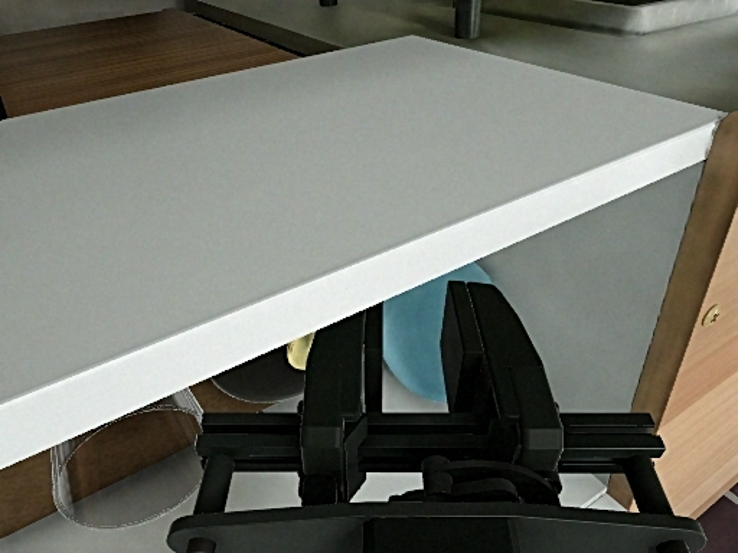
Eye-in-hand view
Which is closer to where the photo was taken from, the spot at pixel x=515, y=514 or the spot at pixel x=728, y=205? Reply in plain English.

Closer: the spot at pixel x=515, y=514

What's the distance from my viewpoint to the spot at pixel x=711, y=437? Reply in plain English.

Close to 248 millimeters.

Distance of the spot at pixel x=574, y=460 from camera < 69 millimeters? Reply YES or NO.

NO

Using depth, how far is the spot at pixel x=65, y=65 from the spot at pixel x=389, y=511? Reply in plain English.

About 358 millimeters.

